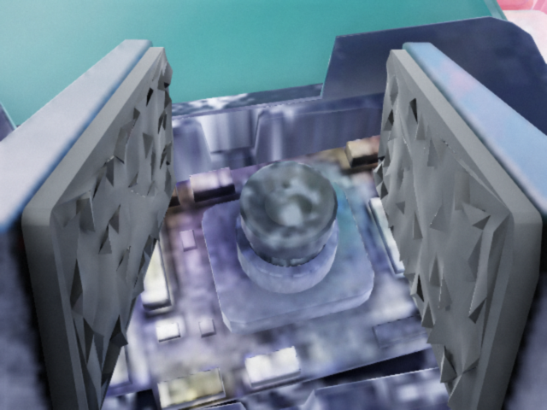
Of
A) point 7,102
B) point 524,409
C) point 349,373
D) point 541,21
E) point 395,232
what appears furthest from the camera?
point 541,21

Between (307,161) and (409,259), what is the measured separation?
0.046 metres

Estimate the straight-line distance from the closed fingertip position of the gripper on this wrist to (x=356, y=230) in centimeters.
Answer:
2.3

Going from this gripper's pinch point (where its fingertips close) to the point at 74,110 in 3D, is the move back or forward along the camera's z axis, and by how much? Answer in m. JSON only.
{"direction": "back", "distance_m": 0.033}

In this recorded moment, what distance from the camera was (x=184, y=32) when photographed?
0.149 metres

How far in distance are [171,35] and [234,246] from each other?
0.232 feet

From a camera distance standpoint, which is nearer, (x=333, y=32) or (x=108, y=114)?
(x=108, y=114)

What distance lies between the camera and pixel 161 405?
91mm

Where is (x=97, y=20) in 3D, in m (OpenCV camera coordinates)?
(-0.044, -0.046, 0.152)

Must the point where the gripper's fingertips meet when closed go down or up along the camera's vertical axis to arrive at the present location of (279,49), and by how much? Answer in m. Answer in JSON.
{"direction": "up", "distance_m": 0.024}

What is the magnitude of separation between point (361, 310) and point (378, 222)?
16 mm

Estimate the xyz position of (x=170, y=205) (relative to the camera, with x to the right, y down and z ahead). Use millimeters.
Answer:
(-18, 0, 110)

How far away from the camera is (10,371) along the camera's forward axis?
0.134ft

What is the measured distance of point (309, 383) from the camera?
103mm

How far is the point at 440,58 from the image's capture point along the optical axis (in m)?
0.079

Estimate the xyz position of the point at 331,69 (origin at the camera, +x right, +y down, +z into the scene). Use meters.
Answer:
(0.011, -0.025, 0.115)

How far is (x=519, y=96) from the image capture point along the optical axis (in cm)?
11.1

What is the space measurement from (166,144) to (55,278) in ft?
0.152

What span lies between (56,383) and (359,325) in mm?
61

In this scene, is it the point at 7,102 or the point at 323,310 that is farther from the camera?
the point at 7,102

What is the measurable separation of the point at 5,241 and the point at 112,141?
0.82 inches

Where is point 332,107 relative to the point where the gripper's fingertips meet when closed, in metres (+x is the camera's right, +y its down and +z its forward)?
(0.010, -0.005, 0.018)

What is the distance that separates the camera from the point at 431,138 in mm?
61

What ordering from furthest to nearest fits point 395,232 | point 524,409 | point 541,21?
1. point 541,21
2. point 395,232
3. point 524,409

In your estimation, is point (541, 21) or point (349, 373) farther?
point (541, 21)

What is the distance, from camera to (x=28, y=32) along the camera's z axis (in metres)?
0.150

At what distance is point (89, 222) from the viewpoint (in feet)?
0.161
